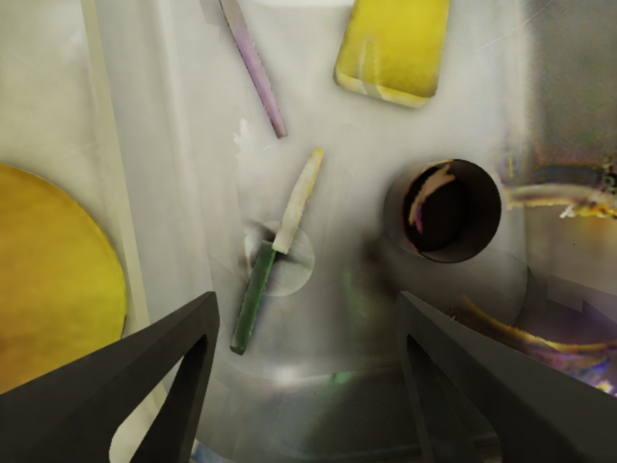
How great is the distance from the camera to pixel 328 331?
11.77 inches

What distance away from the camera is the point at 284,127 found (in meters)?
0.273

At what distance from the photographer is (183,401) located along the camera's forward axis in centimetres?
9.5

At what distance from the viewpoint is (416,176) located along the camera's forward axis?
24.0 centimetres

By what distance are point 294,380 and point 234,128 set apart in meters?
0.218

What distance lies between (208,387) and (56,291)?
16.0 centimetres

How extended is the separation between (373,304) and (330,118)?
164mm

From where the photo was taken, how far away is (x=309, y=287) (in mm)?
295

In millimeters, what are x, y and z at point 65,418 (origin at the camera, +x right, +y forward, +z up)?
(-35, 48, -27)

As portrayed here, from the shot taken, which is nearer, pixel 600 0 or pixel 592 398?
pixel 592 398

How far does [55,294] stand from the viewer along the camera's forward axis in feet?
0.420

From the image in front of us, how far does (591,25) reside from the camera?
0.209 meters

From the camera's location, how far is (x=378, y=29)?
0.823 feet

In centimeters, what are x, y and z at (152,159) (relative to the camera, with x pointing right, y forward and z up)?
(-10.8, 23.5, 5.0)

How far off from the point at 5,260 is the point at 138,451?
0.083m

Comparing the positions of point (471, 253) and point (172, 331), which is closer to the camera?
point (172, 331)

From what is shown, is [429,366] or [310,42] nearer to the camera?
[429,366]
